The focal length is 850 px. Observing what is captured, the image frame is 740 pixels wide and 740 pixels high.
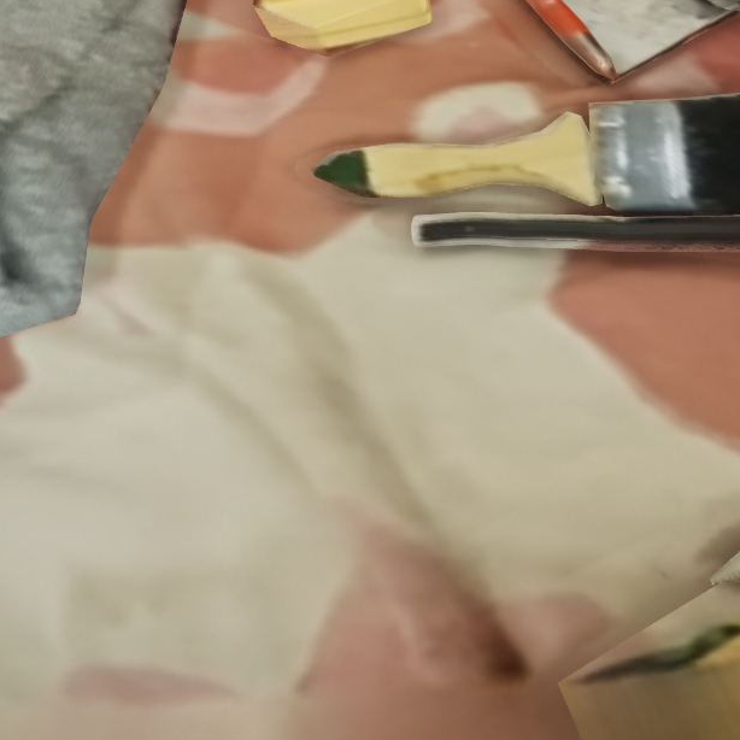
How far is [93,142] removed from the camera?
1.059ft

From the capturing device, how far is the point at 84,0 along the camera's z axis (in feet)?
1.161

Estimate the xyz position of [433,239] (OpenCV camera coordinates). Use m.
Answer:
(0.024, -0.050, 0.308)

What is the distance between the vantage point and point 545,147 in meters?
0.303

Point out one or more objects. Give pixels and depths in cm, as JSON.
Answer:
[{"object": "long black strip", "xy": [501, 229], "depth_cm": 29.7}, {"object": "paint brush", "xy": [673, 176], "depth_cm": 27.7}]

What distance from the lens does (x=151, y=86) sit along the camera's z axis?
1.069 ft

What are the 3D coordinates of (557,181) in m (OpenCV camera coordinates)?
(0.068, -0.069, 0.296)

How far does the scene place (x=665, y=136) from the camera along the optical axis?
0.931ft

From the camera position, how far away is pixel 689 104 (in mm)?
286

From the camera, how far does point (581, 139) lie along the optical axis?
0.981 ft

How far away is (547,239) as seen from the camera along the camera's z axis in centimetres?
29.0
